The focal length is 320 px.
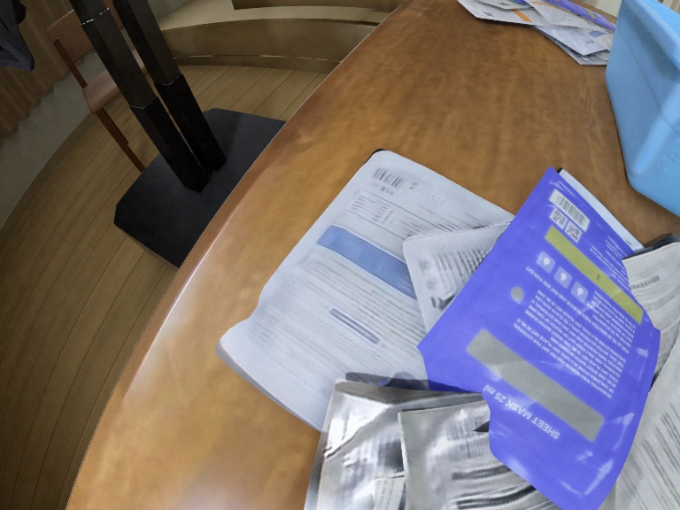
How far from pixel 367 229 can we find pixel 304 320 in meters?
0.06

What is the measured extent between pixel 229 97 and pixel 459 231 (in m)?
1.81

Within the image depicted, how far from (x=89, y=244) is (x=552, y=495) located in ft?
5.73

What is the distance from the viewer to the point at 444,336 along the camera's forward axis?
14.9 cm

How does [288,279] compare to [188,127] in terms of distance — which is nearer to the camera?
[288,279]

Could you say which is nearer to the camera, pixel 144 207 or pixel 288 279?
pixel 288 279

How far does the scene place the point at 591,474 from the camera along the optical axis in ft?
0.28

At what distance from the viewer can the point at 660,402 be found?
0.10m

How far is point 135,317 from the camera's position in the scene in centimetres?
103.8

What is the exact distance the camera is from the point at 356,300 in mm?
166

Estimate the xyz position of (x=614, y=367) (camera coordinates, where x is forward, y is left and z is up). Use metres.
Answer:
(0.112, -0.137, -0.056)

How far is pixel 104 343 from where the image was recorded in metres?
1.00

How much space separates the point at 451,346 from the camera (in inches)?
5.71

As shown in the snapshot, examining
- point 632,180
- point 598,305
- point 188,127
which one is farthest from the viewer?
point 188,127

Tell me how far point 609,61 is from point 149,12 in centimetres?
85.3

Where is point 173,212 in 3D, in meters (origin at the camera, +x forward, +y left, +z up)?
(0.908, 0.521, 0.131)

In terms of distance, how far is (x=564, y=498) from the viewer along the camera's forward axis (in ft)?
0.28
